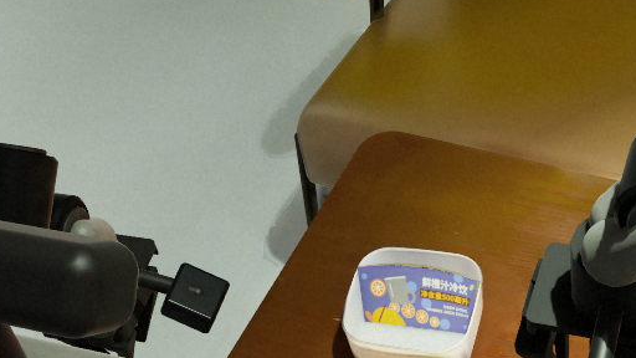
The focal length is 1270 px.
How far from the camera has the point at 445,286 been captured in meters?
1.239

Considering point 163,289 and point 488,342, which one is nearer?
point 163,289

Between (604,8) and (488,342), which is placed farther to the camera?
(604,8)

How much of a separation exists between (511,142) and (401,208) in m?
0.366

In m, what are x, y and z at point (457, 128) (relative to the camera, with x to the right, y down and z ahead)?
(0.190, -0.068, 1.737)

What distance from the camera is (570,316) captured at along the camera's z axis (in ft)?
2.522

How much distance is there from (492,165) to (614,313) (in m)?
0.679

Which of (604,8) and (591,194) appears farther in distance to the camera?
(604,8)

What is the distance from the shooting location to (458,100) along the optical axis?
5.841 ft

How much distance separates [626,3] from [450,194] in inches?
25.52

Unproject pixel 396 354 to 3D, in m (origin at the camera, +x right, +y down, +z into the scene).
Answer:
(0.075, 0.166, 1.203)

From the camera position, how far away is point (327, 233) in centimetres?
137.9

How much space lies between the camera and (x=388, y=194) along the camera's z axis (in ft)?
4.606

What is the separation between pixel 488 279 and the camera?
129.9 centimetres

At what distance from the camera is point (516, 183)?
1385mm

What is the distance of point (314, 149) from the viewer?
180.5 cm

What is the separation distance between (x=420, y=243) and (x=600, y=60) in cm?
58.4

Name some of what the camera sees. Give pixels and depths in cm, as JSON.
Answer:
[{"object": "blue card", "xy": [425, 301], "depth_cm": 125.0}, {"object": "white dish", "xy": [415, 347], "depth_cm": 125.0}]
